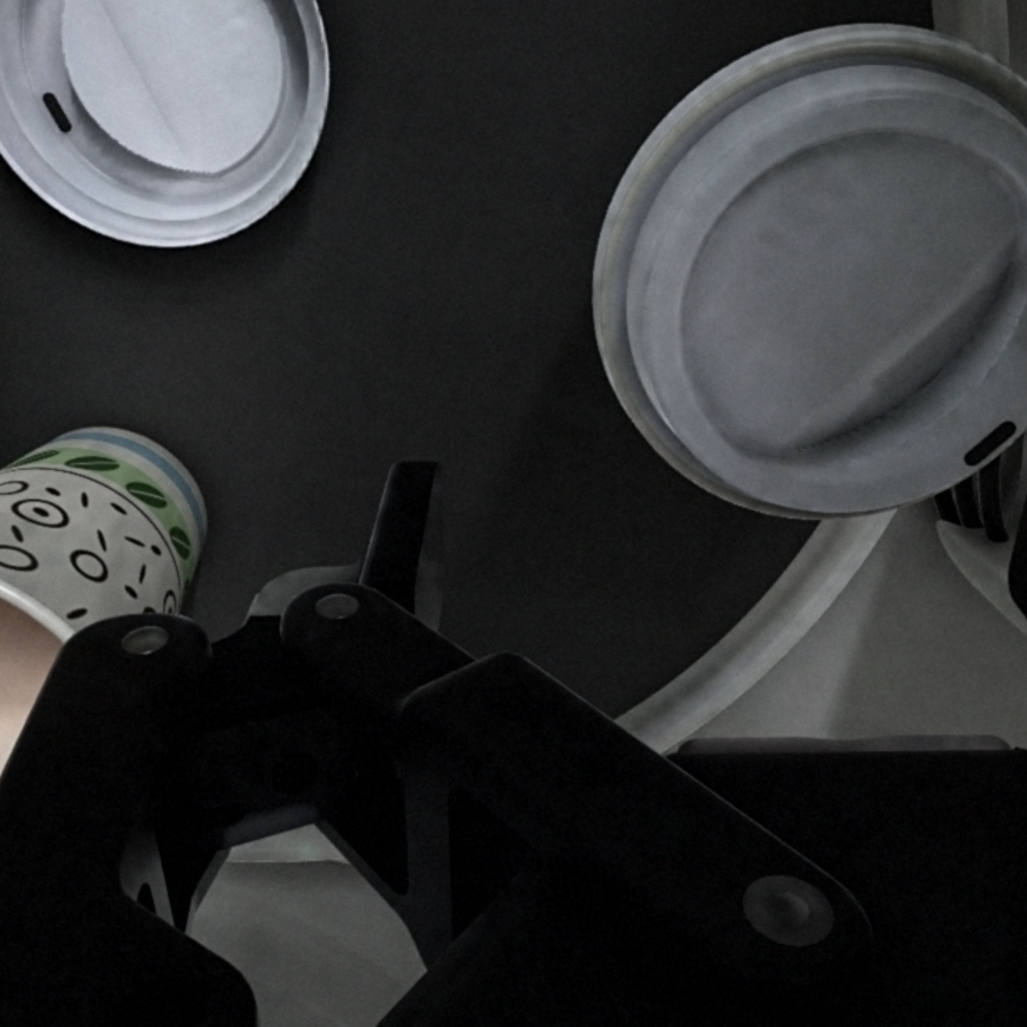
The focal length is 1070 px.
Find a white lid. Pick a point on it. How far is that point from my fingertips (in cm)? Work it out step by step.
Where the fingertips would meet: pixel (715, 485), depth: about 17.0 cm
White lid: pixel (823, 205), depth: about 17.8 cm
Forward = object depth - fingertip depth = 17.8 - 17.0 = 0.8 cm
Right of the fingertips: about 1.9 cm
Down from the fingertips: about -4.7 cm
Straight-line distance = sqrt(forward^2 + right^2 + down^2) = sqrt(0.8^2 + 1.9^2 + (-4.7)^2) = 5.1 cm
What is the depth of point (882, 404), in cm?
20.0
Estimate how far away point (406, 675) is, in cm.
10.1
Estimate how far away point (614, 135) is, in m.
0.292
